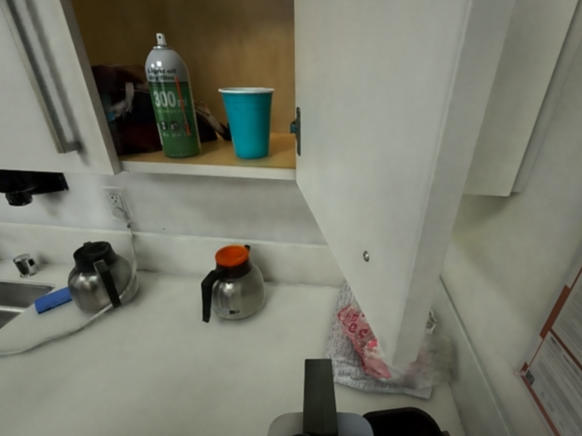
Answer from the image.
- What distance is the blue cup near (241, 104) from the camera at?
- 47.2 centimetres
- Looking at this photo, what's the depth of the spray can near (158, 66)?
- 46.5 centimetres
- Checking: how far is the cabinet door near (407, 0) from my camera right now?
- 12.6 centimetres
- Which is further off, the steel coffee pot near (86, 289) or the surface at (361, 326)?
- The steel coffee pot near (86, 289)
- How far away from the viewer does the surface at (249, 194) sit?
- 85.8 centimetres
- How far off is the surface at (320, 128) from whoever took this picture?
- 29.8 centimetres
